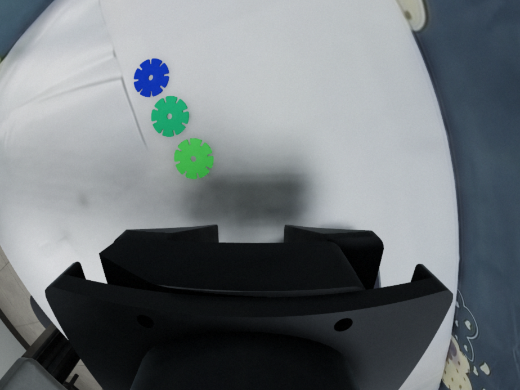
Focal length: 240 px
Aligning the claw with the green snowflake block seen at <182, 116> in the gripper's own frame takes 0.054 m to the left and 0.073 m up.
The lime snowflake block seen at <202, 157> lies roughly 0.076 m from the fingertips.
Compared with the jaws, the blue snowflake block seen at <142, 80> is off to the left.
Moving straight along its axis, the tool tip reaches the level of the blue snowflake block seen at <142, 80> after 0.053 m.
